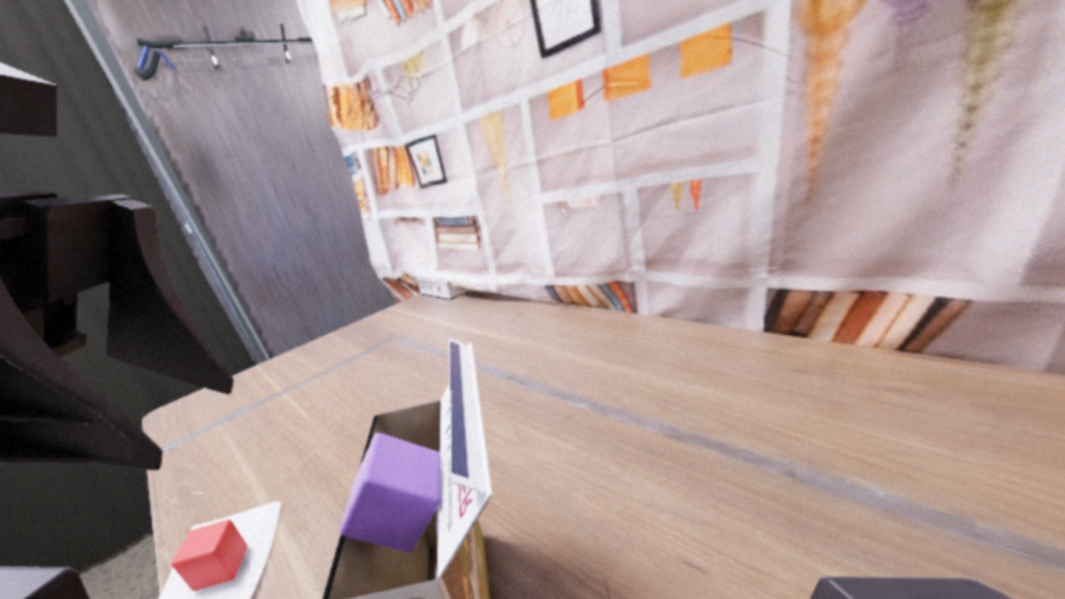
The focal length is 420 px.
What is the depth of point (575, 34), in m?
0.592
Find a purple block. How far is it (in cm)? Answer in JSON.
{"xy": [382, 486], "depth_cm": 20.7}
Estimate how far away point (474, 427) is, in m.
0.207
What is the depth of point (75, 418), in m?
0.193
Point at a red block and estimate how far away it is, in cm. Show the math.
Location: (203, 548)
Edges: (200, 527), (219, 584)
Apparent span = √((219 - 200)² + (584 - 527)²) = 60 px
True span ≈ 5.8 cm
Distance from the camera = focal length × true span / apparent span = 420 × 5.8 / 60 = 40.6 cm
